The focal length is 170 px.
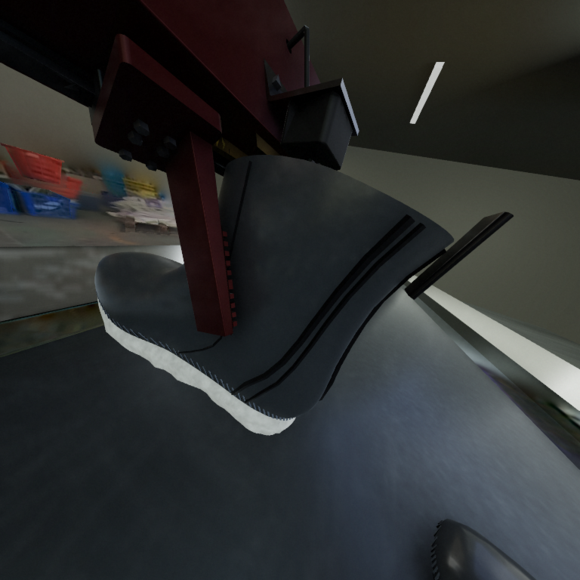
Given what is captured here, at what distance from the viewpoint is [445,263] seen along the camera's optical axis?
0.200 feet

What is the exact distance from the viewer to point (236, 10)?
0.06 meters

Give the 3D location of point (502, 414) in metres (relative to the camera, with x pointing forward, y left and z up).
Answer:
(0.278, -0.353, -0.206)

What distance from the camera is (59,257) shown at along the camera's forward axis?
0.934 feet

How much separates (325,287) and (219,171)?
0.09 meters

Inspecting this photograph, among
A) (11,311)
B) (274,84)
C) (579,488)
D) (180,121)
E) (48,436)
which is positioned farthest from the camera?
(579,488)

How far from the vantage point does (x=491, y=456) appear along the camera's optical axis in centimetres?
20.5

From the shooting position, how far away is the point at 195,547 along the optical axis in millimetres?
101

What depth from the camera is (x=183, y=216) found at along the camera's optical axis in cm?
6.9

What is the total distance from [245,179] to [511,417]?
506 mm

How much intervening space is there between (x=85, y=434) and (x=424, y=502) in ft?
0.95

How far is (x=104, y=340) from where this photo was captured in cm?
20.7

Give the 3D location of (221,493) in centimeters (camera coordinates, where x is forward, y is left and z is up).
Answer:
(12.3, 5.0, -14.9)

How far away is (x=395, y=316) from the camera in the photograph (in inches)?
22.65

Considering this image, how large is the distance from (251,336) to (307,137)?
0.09 metres

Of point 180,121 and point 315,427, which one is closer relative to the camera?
point 180,121

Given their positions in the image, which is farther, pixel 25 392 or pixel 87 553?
pixel 25 392
